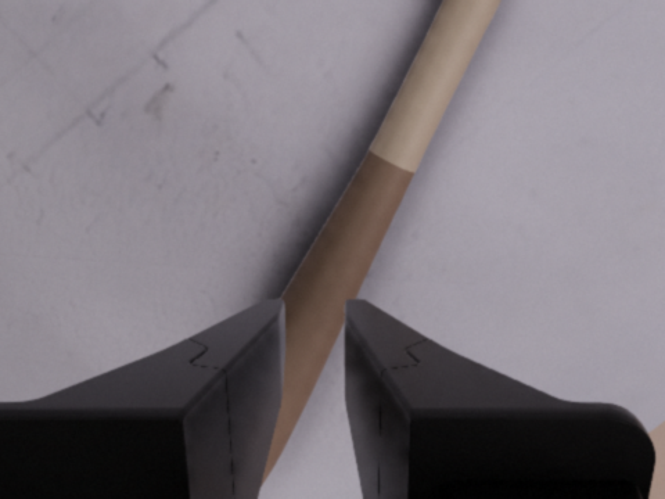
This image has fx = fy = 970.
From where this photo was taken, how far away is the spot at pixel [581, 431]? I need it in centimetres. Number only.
11.2

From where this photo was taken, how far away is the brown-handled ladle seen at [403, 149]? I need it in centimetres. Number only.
26.3

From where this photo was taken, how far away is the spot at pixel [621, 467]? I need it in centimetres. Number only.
11.4

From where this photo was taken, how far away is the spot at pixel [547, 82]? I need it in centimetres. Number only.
27.9

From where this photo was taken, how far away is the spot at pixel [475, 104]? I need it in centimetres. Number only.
27.8

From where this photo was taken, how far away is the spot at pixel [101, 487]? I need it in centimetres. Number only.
11.6

